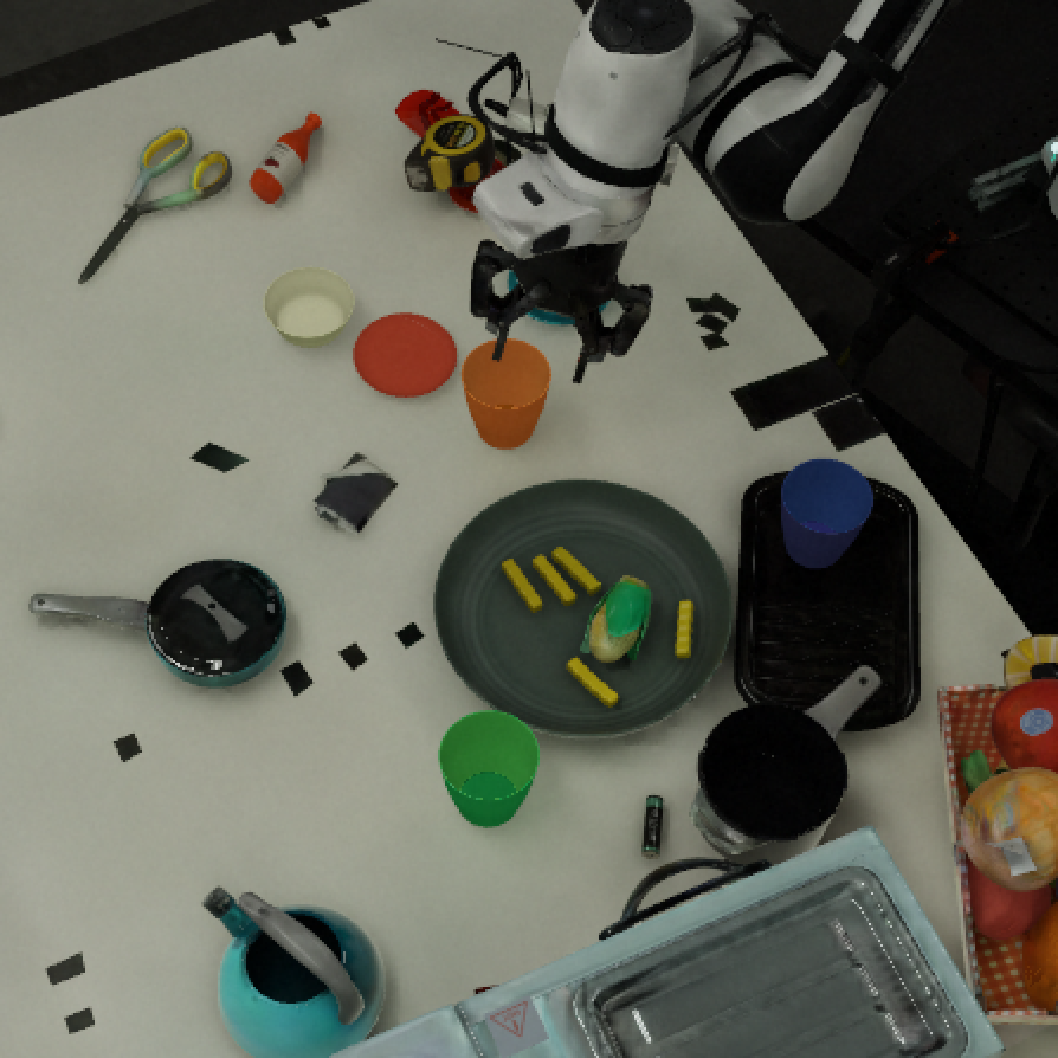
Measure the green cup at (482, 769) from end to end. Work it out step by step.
True size ≈ 8.7 cm
Edge pixels: (461, 814), (510, 715)
Size in the image = √((510 - 461)² + (814 - 715)²) = 110 px
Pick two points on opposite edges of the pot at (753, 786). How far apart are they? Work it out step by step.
True size ≈ 11.2 cm
Edge pixels: (710, 733), (846, 779)
Size in the image = √((846 - 710)² + (779 - 733)²) = 144 px
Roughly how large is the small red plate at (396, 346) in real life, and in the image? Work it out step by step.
True size ≈ 9.5 cm
Edge pixels: (353, 355), (456, 355)
Size in the image = 456 - 353 = 103 px
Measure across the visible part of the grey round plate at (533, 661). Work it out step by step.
True size ≈ 25.2 cm
Edge pixels: (433, 609), (733, 609)
Size in the image = 733 - 433 = 300 px
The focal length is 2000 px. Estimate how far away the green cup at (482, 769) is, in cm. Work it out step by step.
Distance = focal length × true size / size in the image = 2000 × 8.7 / 110 = 158.2 cm
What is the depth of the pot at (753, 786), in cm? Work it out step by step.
Distance = focal length × true size / size in the image = 2000 × 11.2 / 144 = 155.6 cm
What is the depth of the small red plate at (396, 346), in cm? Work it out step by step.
Distance = focal length × true size / size in the image = 2000 × 9.5 / 103 = 184.5 cm
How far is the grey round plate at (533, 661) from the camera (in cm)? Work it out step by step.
Distance = focal length × true size / size in the image = 2000 × 25.2 / 300 = 168.0 cm
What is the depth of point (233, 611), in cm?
165.1
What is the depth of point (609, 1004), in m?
1.325
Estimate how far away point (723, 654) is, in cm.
165.3
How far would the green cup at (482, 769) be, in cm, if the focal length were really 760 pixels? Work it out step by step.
Distance = focal length × true size / size in the image = 760 × 8.7 / 110 = 60.1 cm
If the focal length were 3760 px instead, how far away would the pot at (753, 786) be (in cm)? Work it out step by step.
Distance = focal length × true size / size in the image = 3760 × 11.2 / 144 = 292.4 cm
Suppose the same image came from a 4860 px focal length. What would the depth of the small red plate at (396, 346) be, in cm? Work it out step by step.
Distance = focal length × true size / size in the image = 4860 × 9.5 / 103 = 448.3 cm
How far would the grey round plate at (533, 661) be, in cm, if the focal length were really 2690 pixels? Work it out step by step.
Distance = focal length × true size / size in the image = 2690 × 25.2 / 300 = 226.0 cm
